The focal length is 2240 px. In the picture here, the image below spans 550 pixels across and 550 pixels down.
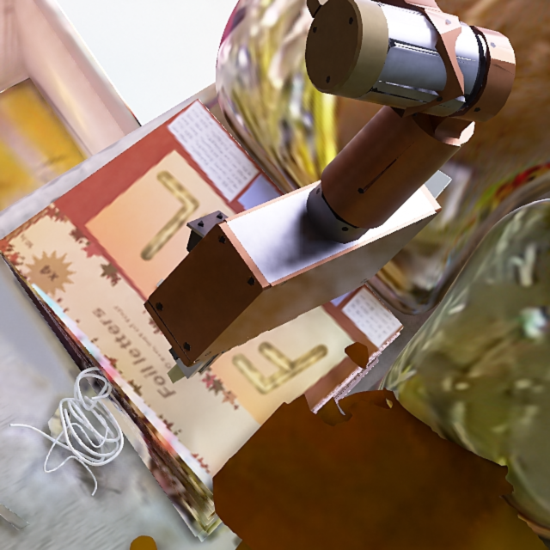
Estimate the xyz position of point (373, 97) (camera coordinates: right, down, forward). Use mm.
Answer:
(48, -86, 1080)

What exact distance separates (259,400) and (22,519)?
0.163m

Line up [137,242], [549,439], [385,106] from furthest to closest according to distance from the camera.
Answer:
[137,242] > [549,439] > [385,106]

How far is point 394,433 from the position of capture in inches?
53.13

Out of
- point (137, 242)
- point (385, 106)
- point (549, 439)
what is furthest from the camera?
point (137, 242)

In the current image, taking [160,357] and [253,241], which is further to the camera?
[160,357]

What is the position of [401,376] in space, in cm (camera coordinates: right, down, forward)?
(7.7, 6.2, 135.7)

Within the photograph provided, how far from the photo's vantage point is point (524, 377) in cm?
133.4

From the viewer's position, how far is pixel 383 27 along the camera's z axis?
1.064 metres

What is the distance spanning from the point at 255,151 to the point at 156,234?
85 millimetres

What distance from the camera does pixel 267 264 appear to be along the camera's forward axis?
1.164 metres

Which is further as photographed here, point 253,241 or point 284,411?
point 284,411

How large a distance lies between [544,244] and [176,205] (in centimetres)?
23.1

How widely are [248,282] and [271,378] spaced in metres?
0.235

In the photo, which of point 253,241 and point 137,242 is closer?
point 253,241

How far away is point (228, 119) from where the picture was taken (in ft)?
4.705

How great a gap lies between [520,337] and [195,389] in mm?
203

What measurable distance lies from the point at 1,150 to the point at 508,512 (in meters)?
1.025

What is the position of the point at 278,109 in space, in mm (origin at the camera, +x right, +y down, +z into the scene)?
(2, -103, 1398)

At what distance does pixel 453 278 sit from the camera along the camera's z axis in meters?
1.398

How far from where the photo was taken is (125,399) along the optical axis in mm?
1377

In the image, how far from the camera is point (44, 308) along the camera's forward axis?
4.591 ft

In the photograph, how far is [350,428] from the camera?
1358mm
